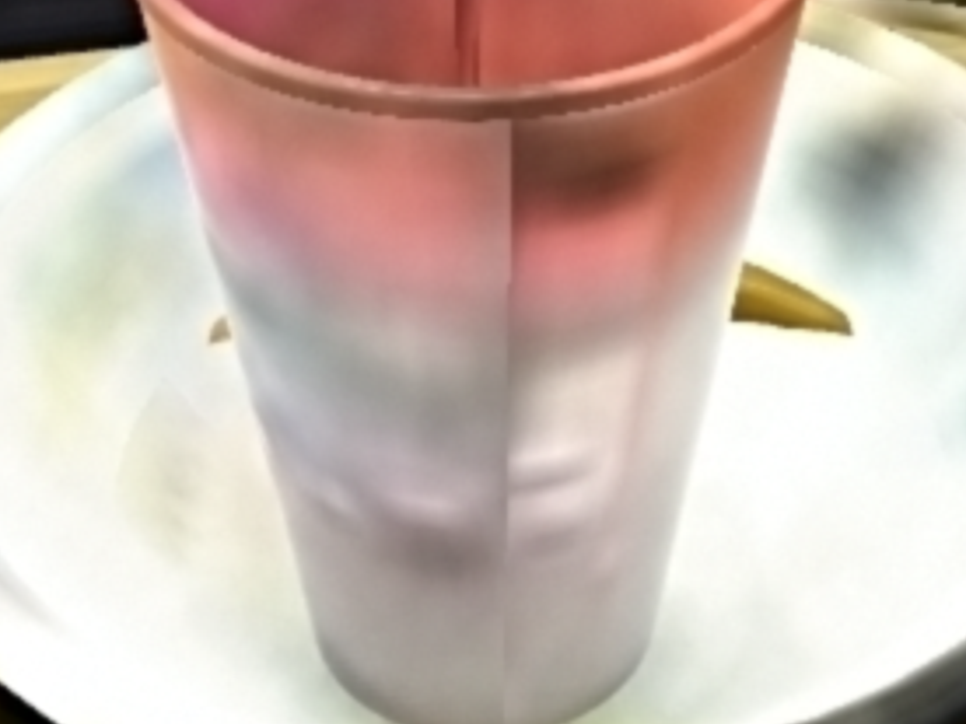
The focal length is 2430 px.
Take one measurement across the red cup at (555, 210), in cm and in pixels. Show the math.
Actual size ≈ 6.9 cm
Edges: (224, 305), (769, 149)
Size in the image = √((769 − 224)² + (305 − 149)²) = 567 px
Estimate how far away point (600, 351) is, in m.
0.287
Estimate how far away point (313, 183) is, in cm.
26.7
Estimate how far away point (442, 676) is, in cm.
32.7
